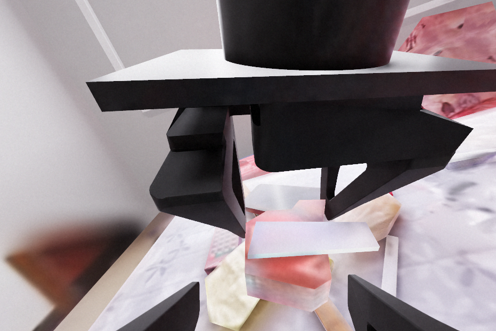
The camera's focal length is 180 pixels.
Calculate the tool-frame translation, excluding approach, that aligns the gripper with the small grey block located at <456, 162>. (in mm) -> Right by 283 mm, then up by 31 mm
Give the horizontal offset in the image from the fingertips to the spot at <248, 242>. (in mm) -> Left by 13 mm
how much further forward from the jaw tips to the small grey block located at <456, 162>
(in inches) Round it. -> 8 in
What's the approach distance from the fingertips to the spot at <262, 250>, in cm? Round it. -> 1 cm
